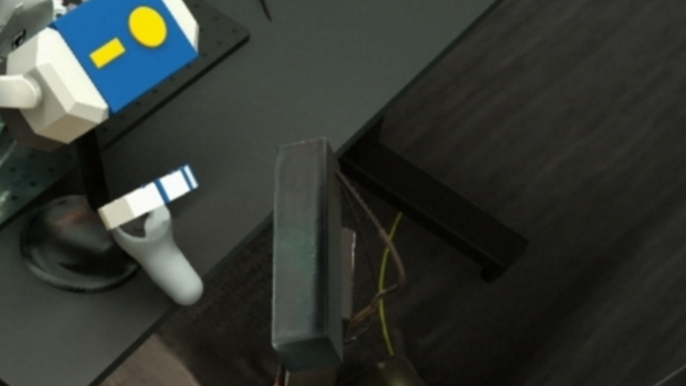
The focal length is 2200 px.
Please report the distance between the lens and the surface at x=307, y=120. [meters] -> 2.19
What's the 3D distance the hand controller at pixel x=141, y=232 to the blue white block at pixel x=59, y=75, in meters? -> 0.16
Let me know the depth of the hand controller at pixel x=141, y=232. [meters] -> 1.93
